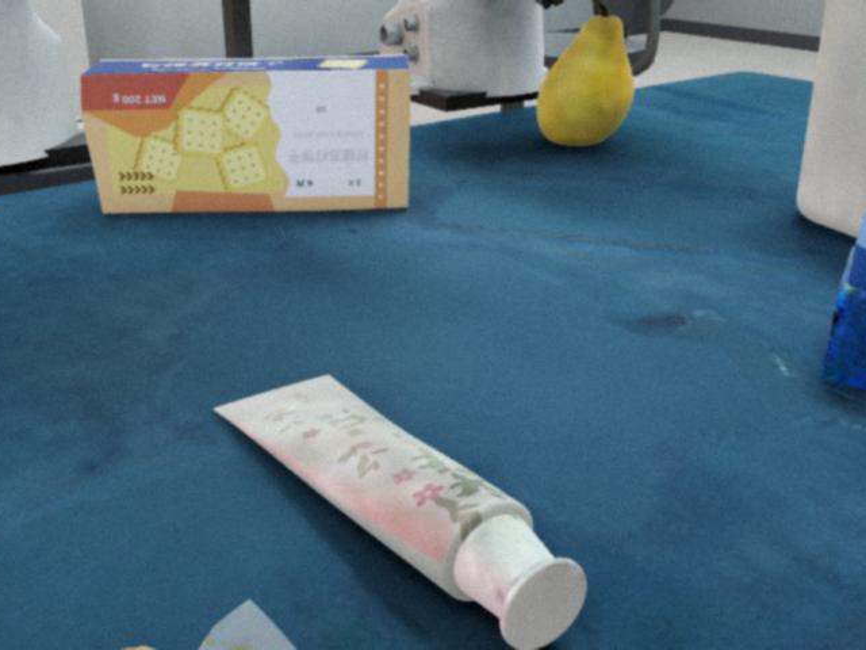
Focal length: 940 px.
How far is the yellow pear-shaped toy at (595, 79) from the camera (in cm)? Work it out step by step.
Actual size ≈ 9.9 cm
Endpoints: (557, 143), (623, 33)
Apparent size = √((623 − 557)² + (143 − 33)²) = 128 px
Depth = focal length × actual size / apparent size = 940 × 9.9 / 128 = 72.7 cm
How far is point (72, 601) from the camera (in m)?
0.283
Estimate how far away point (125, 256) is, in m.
0.550
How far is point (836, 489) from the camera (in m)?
0.336
